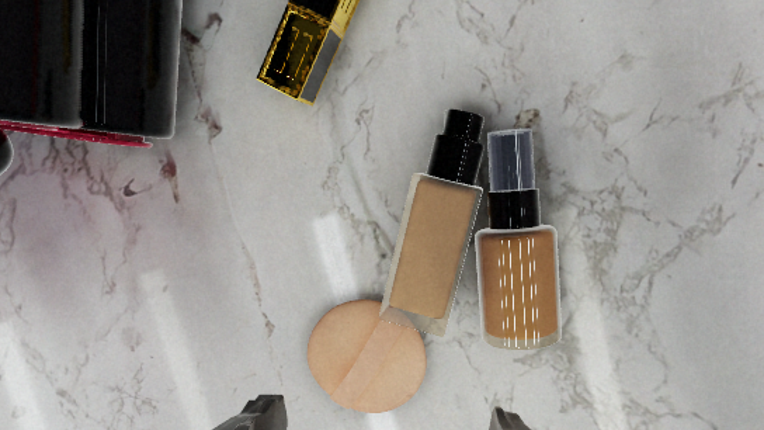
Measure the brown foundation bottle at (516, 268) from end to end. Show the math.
Actual size ≈ 6.9 cm
Edges: (513, 191), (521, 349)
Size in the image = √((521 − 513)² + (349 − 191)²) = 158 px
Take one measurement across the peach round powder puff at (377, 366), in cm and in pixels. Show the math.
Actual size ≈ 6.3 cm
Edges: (318, 321), (414, 395)
Size in the image = √((414 − 318)² + (395 − 321)²) = 121 px
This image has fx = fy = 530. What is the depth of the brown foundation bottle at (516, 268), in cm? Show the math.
Distance from the camera = focal length × actual size / size in the image = 530 × 6.9 / 158 = 23.1 cm
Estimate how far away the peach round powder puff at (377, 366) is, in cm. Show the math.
Distance from the camera = focal length × actual size / size in the image = 530 × 6.3 / 121 = 27.6 cm
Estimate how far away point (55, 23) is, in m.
0.181
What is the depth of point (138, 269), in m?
0.297
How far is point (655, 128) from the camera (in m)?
0.247
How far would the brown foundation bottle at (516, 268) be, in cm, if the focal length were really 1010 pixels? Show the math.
Distance from the camera = focal length × actual size / size in the image = 1010 × 6.9 / 158 = 44.1 cm
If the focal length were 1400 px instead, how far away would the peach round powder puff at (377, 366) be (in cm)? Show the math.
Distance from the camera = focal length × actual size / size in the image = 1400 × 6.3 / 121 = 72.9 cm
